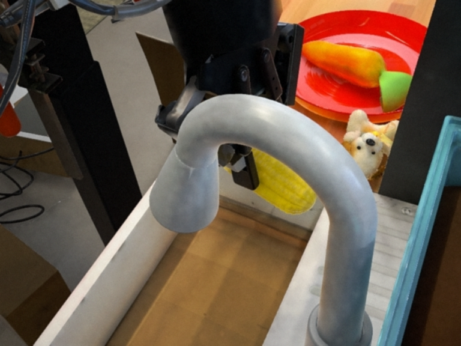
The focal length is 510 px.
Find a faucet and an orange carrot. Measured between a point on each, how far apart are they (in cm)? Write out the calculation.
Faucet: at (349, 270), depth ~ 21.8 cm
Orange carrot: at (368, 65), depth ~ 48.9 cm
Offset in the image plane ~ 16.7 cm
Depth offset = 48.9 - 21.8 = 27.1 cm
Straight-line distance = sqrt(offset in the image plane**2 + depth offset**2) = sqrt(16.7**2 + 27.1**2) = 31.8 cm
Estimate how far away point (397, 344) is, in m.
0.19
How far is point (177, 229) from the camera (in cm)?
27.0
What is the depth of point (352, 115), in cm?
45.3
